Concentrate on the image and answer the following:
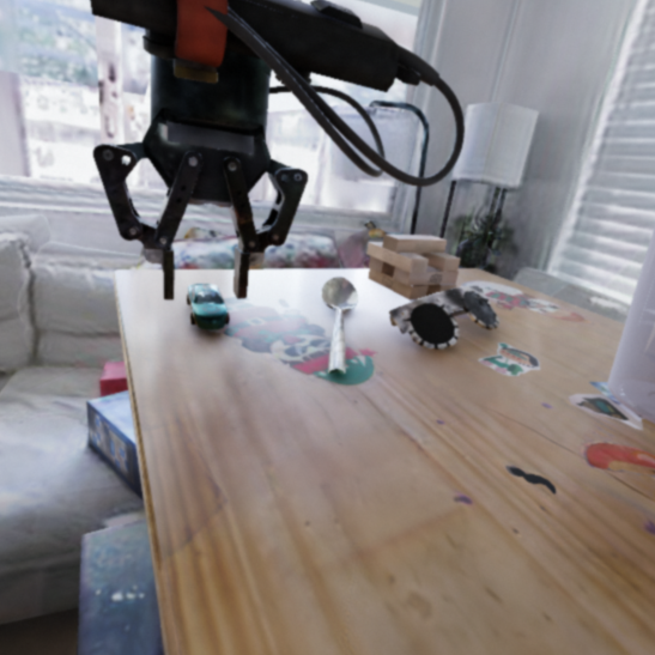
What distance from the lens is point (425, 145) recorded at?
5.506ft

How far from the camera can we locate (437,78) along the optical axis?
0.234 m

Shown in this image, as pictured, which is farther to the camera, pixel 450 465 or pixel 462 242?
pixel 462 242

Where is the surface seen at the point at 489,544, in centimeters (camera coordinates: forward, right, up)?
(16.2, 6.2, -8.3)

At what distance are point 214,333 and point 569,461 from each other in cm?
23.3

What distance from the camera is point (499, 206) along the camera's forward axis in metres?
1.899

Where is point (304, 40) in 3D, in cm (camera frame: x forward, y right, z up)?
(18.6, -1.1, 13.4)

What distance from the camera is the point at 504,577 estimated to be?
0.150m

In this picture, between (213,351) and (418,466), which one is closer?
(418,466)

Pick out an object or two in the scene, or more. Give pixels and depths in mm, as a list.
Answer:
- potted plant [467,259]: 1968 mm
- green toy car [208,301]: 317 mm
- metal spoon [341,296]: 399 mm
- wooden block [378,277]: 477 mm
- lamp [484,162]: 1747 mm
- white sunglasses [425,325]: 334 mm

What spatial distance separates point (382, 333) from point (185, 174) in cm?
19.0

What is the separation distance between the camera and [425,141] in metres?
1.672

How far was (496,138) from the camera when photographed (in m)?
1.709

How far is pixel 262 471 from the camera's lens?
0.182 m

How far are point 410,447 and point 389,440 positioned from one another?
0.011 metres

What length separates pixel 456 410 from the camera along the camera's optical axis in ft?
0.816

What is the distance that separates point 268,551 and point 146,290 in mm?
278
